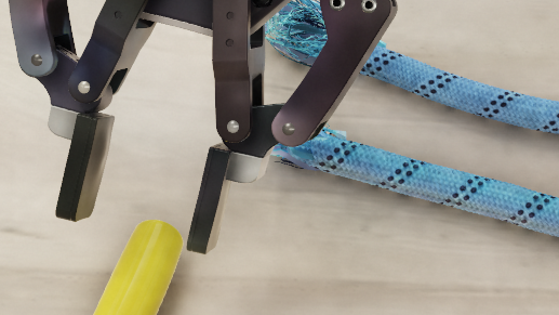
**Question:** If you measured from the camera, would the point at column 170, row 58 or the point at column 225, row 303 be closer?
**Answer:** the point at column 225, row 303

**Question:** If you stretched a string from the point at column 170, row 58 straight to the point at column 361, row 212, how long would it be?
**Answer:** 0.113 m

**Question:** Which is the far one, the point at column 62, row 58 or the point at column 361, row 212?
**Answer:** the point at column 361, row 212

